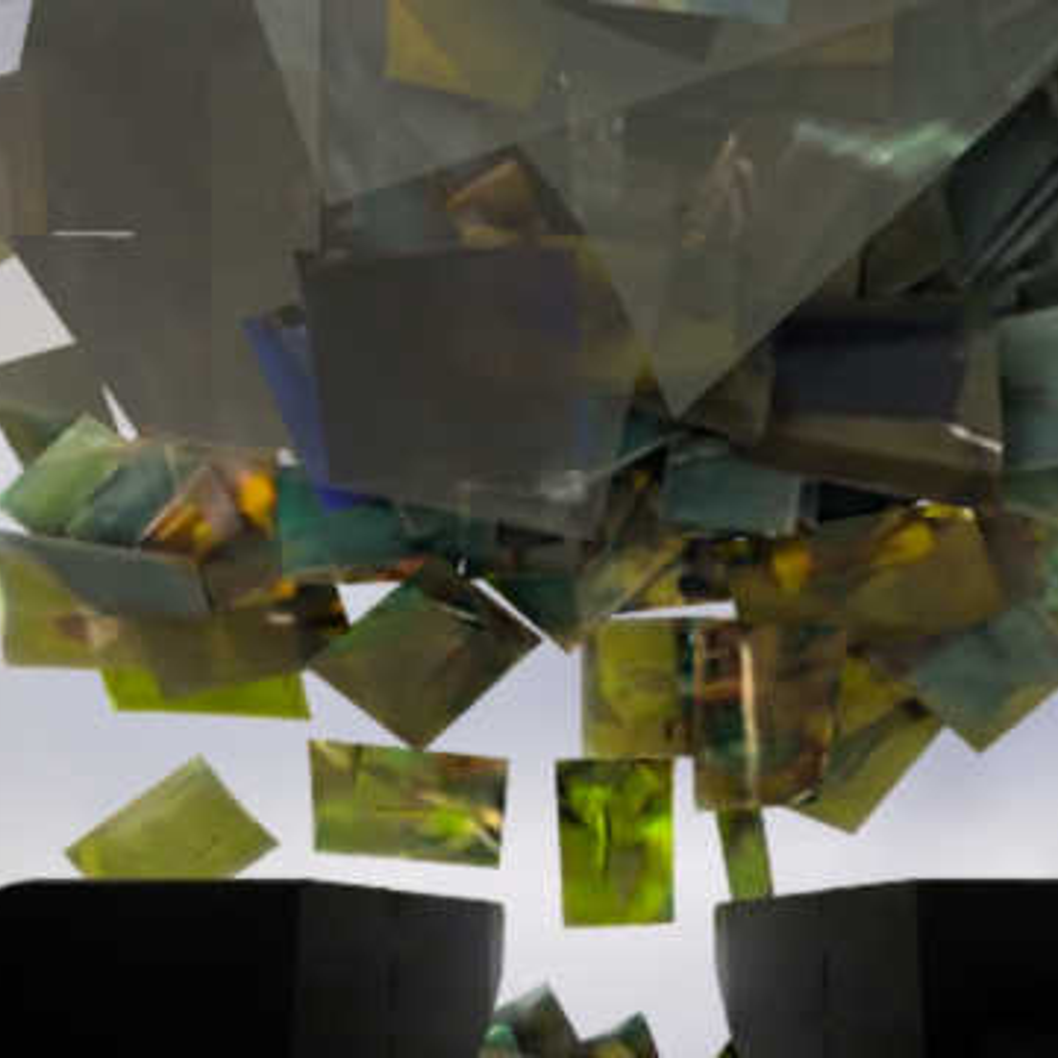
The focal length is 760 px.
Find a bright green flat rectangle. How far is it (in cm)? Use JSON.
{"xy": [624, 889], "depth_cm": 17.2}
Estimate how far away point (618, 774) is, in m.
0.166
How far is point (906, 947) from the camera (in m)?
0.062
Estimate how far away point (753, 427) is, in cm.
13.1
